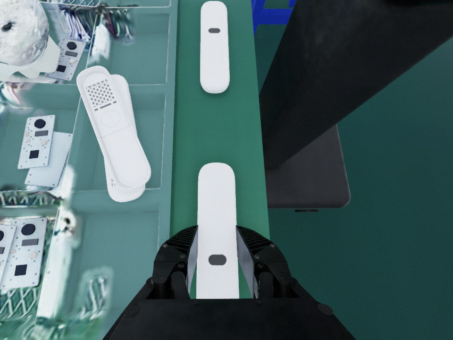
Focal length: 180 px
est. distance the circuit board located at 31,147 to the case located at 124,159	4.9 inches
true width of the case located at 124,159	1.5 inches
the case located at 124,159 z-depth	7.4 inches
